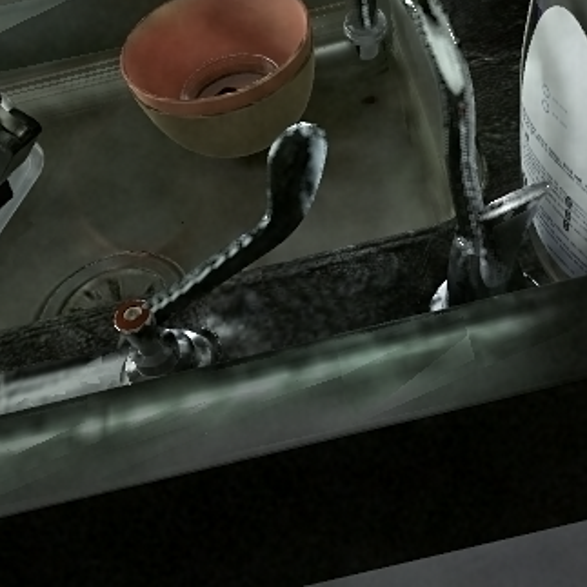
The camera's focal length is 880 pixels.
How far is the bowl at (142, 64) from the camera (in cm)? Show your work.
Real size: about 15.0 cm
Edge pixels: (125, 79), (308, 17)
Apparent size = sqrt((308 - 125)^2 + (79 - 17)^2) = 193 px
Distance = focal length * real size / apparent size = 880 * 15.0 / 193 = 68.4 cm
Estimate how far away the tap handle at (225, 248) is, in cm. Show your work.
Real size: about 11.2 cm
Edge pixels: (135, 346), (326, 140)
Apparent size = sqrt((326 - 135)^2 + (346 - 140)^2) = 281 px
Distance = focal length * real size / apparent size = 880 * 11.2 / 281 = 35.1 cm
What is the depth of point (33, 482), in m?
0.261
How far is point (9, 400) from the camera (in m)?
0.390
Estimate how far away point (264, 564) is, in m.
0.309
